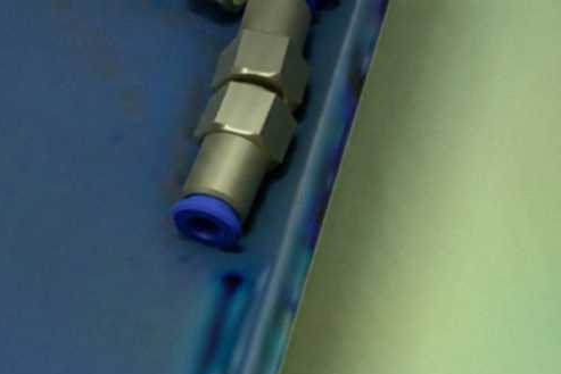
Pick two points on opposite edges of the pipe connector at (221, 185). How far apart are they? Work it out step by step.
Physical size ≈ 3.0 cm
Edge pixels: (197, 242), (263, 87)
Size in the image = √((263 − 197)² + (242 − 87)²) = 168 px
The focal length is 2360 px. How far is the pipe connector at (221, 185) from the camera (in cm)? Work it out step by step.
Distance = focal length × physical size ÷ size in the image = 2360 × 3.0 ÷ 168 = 42.1 cm
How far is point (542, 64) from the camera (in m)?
0.440
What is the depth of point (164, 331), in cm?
40.8
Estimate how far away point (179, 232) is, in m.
0.419
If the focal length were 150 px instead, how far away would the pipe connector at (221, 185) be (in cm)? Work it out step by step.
Distance = focal length × physical size ÷ size in the image = 150 × 3.0 ÷ 168 = 2.7 cm
